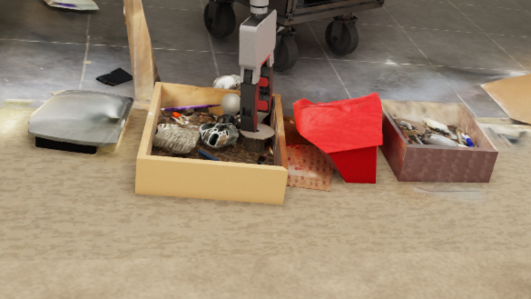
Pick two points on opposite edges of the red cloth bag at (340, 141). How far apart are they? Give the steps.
Physical size ~ 23.2 cm
Endpoints: (337, 100), (343, 179)
Size in pixels = sqrt((343 - 337)**2 + (179 - 100)**2) = 79 px
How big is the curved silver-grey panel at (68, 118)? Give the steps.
Physical size ~ 24.4 cm
Endpoints: (30, 114), (124, 126)
Size in pixels = sqrt((124 - 30)**2 + (126 - 114)**2) = 95 px
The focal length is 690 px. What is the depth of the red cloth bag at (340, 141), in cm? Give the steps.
Depth = focal length * physical size / size in pixels = 690 * 23.2 / 79 = 202.6 cm
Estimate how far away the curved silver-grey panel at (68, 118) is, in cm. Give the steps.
Depth = focal length * physical size / size in pixels = 690 * 24.4 / 95 = 177.2 cm
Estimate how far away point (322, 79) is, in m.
2.427
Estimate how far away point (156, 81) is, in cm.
203.7
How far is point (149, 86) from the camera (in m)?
2.038
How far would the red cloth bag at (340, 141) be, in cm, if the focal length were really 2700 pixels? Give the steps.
Depth = focal length * physical size / size in pixels = 2700 * 23.2 / 79 = 792.9 cm
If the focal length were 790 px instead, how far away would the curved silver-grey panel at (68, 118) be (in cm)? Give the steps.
Depth = focal length * physical size / size in pixels = 790 * 24.4 / 95 = 202.9 cm
